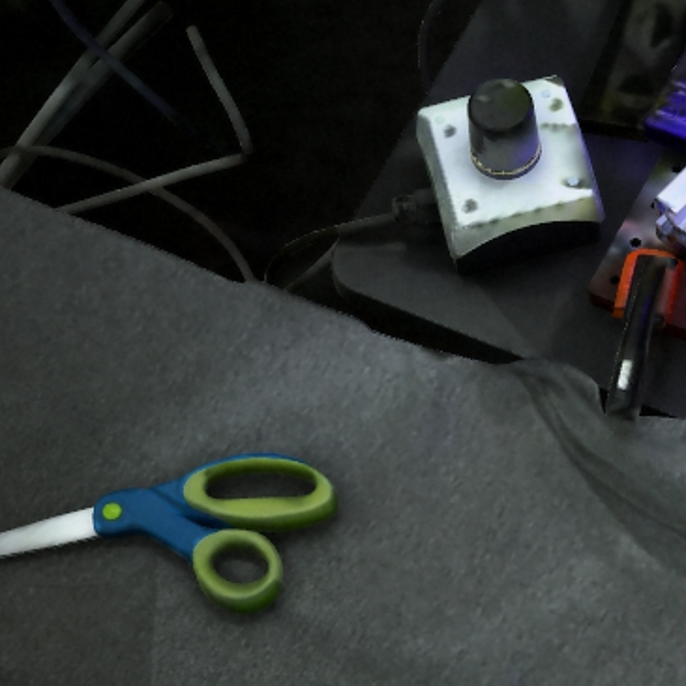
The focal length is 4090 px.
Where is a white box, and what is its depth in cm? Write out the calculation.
Pixel: (492, 158)
Edges: (393, 200), (586, 150)
Span in the image = sqrt((586 - 393)^2 + (200 - 150)^2) = 199 px
True span ≈ 10.7 cm
Distance from the camera = focal length * true span / span in the image = 4090 * 10.7 / 199 = 219.9 cm
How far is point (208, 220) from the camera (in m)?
2.952
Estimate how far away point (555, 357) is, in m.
2.146
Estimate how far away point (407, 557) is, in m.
2.087
